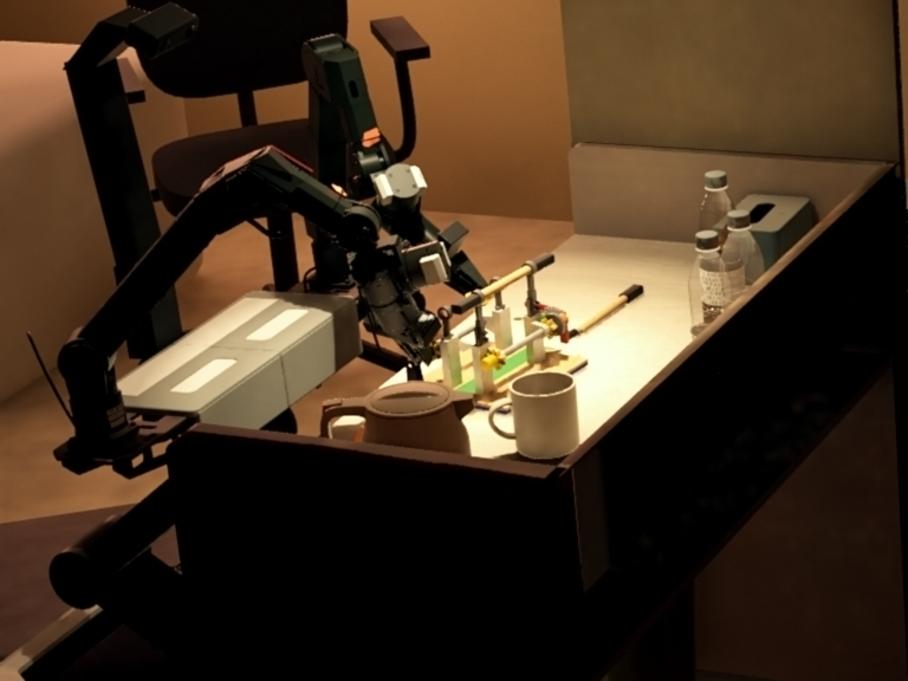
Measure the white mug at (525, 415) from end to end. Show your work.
True span ≈ 11.9 cm
Edges: (488, 418), (577, 412)
Span in the image = √((577 - 488)² + (418 - 412)²) = 89 px
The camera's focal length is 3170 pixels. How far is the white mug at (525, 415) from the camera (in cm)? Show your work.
Distance from the camera = focal length × true span / span in the image = 3170 × 11.9 / 89 = 423.9 cm
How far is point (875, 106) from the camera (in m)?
4.74
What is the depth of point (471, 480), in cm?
379.5
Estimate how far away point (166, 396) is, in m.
4.52
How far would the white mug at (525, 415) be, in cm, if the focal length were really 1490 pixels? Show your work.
Distance from the camera = focal length × true span / span in the image = 1490 × 11.9 / 89 = 199.2 cm
